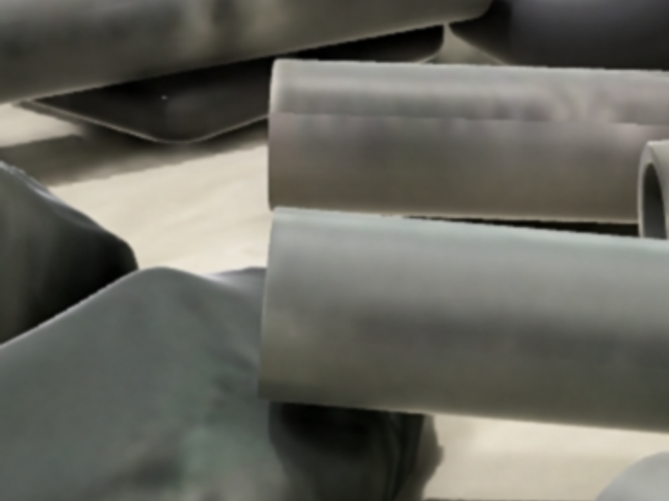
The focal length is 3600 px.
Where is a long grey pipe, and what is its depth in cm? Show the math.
Pixel: (426, 287)
Edges: (583, 427), (600, 234)
Apparent span = sqrt((600 - 583)**2 + (427 - 234)**2) = 194 px
Physical span ~ 2.5 cm
Depth = focal length * physical span / apparent span = 3600 * 2.5 / 194 = 46.4 cm
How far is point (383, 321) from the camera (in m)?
0.463
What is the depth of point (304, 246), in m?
0.466
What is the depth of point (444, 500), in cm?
48.9
